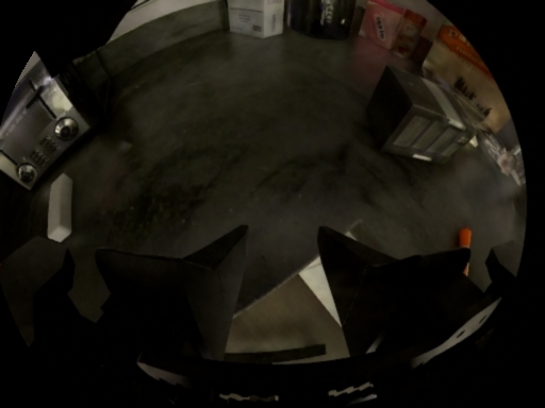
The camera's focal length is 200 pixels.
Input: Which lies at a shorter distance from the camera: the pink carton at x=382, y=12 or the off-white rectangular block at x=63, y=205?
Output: off-white rectangular block
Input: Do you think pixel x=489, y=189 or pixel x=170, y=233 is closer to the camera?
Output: pixel x=170, y=233
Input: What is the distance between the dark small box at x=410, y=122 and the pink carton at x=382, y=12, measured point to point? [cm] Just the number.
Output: 55.3
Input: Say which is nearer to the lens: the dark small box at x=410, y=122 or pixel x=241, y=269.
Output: pixel x=241, y=269
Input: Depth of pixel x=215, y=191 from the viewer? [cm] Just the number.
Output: 19.2
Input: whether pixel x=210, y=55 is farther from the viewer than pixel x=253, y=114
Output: Yes
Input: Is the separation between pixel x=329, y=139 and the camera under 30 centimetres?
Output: Yes
